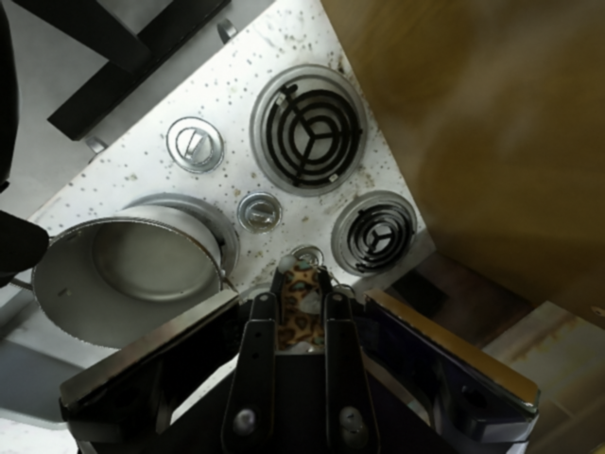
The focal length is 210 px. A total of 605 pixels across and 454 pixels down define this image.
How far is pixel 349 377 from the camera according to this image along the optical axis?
0.060 m

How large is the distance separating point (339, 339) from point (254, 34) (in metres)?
0.255

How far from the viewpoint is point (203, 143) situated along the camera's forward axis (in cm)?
20.4

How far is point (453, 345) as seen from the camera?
0.070 metres

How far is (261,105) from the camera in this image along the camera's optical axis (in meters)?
0.204

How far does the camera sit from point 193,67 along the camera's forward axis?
62.7 cm

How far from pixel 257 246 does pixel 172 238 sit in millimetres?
94

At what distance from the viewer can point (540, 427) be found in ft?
0.534

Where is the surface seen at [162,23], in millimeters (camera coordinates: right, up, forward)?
(-371, 539, 552)

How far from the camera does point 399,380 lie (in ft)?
0.290

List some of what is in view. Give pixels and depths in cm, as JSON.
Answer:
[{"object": "stove knob", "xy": [197, 153], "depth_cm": 20.5}]

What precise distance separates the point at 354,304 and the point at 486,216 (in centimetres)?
18.7

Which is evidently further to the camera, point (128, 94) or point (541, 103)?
point (128, 94)

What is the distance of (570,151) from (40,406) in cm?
61.3

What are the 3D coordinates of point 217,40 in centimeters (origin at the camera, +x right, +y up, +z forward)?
(-25.1, 55.3, 61.8)

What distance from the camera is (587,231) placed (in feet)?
0.448

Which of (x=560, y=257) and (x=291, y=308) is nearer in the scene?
(x=291, y=308)

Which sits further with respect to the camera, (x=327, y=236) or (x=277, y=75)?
(x=327, y=236)
